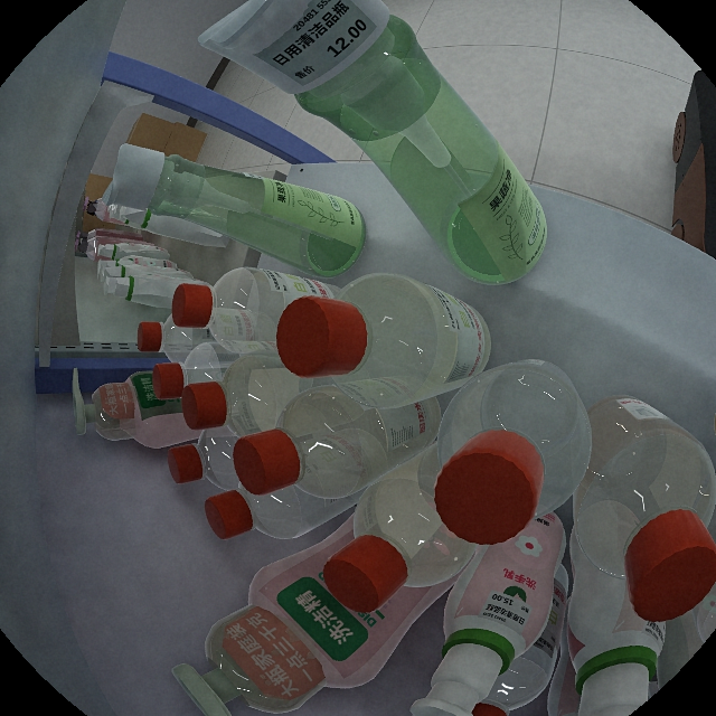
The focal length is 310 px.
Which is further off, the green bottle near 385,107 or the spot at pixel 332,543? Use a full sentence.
Of the green bottle near 385,107 and the spot at pixel 332,543, the one farther from the camera is the spot at pixel 332,543.
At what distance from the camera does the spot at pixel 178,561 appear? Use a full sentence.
The estimated depth of the spot at pixel 178,561 from the camera is 16 centimetres.
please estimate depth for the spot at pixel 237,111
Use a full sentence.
The range from the camera to the spot at pixel 237,111 is 26 centimetres.
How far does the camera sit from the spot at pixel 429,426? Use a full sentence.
In camera coordinates, the spot at pixel 429,426 has a depth of 22 centimetres.
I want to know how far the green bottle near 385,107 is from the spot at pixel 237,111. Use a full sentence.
The direct distance between the green bottle near 385,107 and the spot at pixel 237,111 works out to 32 centimetres.
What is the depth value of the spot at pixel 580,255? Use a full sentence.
The distance between the lens and the spot at pixel 580,255 is 18 centimetres.
